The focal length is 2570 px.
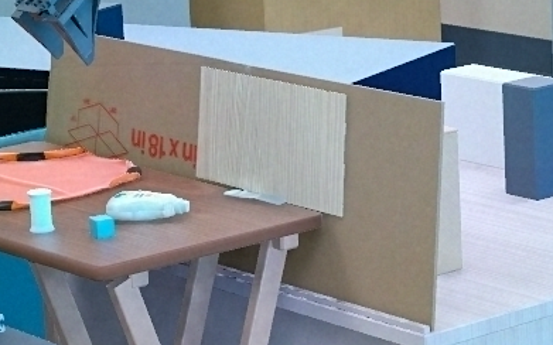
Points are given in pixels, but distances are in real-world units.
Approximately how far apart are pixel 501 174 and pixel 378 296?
0.725 meters

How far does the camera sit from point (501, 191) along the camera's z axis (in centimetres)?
364.8

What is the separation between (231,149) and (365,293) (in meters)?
0.305

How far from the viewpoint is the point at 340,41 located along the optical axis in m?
4.471

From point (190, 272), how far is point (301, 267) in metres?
0.152

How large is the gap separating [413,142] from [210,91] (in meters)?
0.396

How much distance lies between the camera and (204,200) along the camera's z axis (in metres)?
3.226

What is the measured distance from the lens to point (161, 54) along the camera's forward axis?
11.099 ft

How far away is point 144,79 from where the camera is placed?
3418mm

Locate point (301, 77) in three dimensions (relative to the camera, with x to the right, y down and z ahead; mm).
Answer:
(31, -117, 3153)

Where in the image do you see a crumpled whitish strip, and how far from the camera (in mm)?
(265, 198), 3202 mm

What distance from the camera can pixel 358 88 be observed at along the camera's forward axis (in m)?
3.069

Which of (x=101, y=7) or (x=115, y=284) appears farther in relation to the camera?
(x=101, y=7)

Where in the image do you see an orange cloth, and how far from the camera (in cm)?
(28, 173), 341.1 cm

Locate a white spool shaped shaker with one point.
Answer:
(36, 195)

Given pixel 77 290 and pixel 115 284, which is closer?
pixel 115 284

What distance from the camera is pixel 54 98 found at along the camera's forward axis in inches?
141.54

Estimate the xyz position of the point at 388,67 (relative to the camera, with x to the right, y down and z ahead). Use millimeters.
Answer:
(184, -173, 4221)

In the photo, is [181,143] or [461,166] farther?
[461,166]

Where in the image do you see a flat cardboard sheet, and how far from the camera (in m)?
[399, 279], 3.035 m

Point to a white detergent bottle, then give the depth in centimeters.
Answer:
[118,205], 312.5 centimeters

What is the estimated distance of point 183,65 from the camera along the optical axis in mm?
3347
